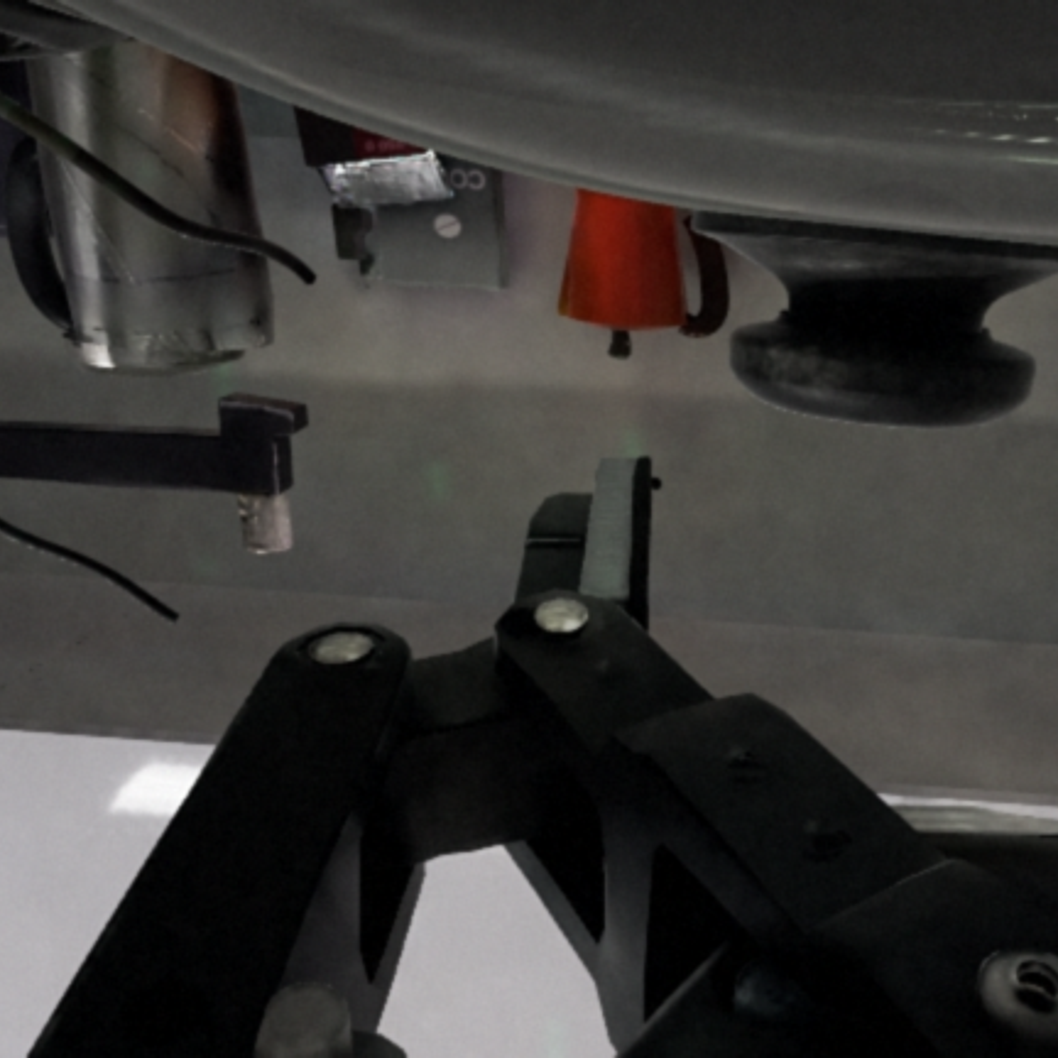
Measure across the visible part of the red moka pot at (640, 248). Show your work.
Physical size ≈ 12.9 cm
Edge pixels: (563, 267), (729, 294)
Apparent size = √((729 − 563)² + (294 − 267)²) = 168 px
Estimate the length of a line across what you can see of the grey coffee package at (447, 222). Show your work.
Physical size ≈ 10.3 cm
Edge pixels: (377, 222), (503, 222)
Apparent size = 503 − 377 = 126 px
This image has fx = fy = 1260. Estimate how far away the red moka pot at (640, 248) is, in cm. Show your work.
Distance from the camera = focal length × physical size ÷ apparent size = 1260 × 12.9 ÷ 168 = 96.8 cm
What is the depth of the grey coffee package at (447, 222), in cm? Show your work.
Distance from the camera = focal length × physical size ÷ apparent size = 1260 × 10.3 ÷ 126 = 103.0 cm
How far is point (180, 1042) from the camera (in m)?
0.070
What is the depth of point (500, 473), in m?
1.118
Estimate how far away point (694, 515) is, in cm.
111.8
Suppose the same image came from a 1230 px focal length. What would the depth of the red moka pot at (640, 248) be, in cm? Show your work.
Distance from the camera = focal length × physical size ÷ apparent size = 1230 × 12.9 ÷ 168 = 94.4 cm
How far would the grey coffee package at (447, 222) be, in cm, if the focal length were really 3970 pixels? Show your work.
Distance from the camera = focal length × physical size ÷ apparent size = 3970 × 10.3 ÷ 126 = 324.5 cm
